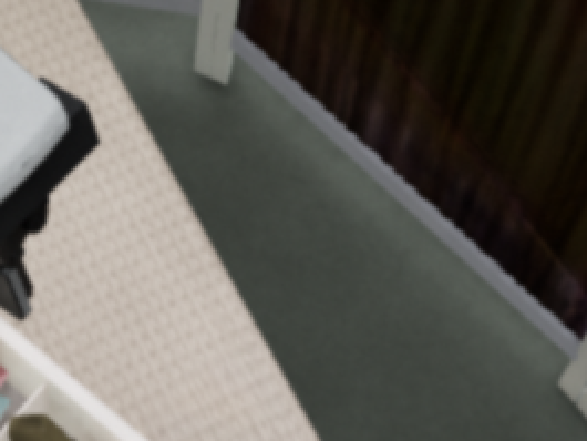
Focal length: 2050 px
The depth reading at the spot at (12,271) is 93 cm.
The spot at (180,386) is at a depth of 119 cm.
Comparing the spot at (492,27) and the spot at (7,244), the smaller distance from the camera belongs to the spot at (7,244).
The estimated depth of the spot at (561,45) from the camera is 156 cm.
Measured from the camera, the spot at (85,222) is 123 cm away.
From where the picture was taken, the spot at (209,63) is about 209 cm away.
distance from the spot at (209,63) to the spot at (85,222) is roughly 87 cm
